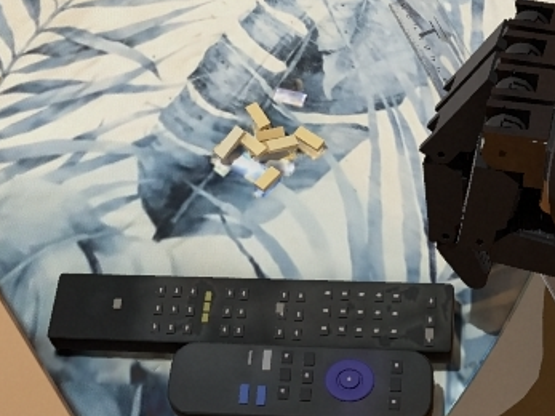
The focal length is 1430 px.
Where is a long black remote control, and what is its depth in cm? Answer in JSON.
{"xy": [411, 312], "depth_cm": 76.7}
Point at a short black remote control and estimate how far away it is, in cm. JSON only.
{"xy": [210, 380], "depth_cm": 75.6}
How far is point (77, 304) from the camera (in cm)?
80.1
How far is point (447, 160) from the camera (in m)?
0.70
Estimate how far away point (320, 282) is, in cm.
78.6
